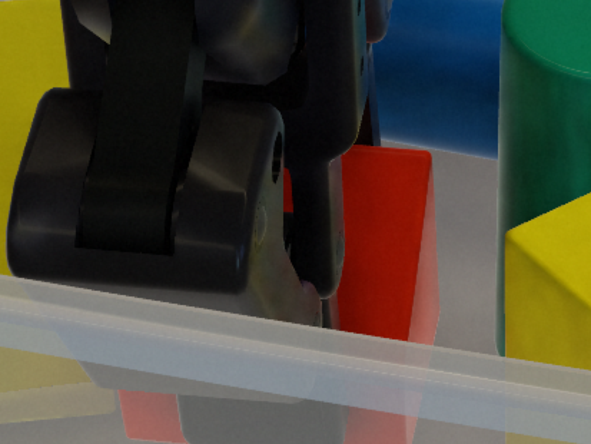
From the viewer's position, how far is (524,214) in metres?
0.55

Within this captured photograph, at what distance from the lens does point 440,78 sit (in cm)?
58.9

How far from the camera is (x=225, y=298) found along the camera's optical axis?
0.45m

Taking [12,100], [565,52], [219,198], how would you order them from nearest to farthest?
[219,198]
[565,52]
[12,100]

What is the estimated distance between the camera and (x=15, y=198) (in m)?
0.45

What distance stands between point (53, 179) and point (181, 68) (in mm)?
19

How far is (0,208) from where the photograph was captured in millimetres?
581

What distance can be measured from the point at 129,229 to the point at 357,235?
10.2 cm

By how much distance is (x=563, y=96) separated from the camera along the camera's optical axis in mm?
530

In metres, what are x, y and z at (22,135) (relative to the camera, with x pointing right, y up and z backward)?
(-0.039, 0.012, -0.586)

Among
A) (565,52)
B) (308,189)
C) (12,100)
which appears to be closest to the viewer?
(308,189)

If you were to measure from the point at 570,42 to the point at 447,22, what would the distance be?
5.9cm

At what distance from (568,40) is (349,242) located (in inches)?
1.59

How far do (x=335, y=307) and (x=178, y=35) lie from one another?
0.08m

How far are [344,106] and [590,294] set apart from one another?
3.8 centimetres

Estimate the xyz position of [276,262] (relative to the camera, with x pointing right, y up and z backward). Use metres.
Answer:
(-0.002, -0.005, -0.463)

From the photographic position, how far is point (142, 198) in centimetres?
44.6

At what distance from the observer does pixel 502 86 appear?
21.33 inches

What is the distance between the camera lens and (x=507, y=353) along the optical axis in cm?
51.8

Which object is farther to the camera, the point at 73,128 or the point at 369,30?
the point at 369,30

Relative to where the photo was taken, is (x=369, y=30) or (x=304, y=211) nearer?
(x=304, y=211)

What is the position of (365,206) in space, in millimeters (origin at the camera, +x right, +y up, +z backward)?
(9, 2, -546)

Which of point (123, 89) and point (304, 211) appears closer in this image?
point (123, 89)
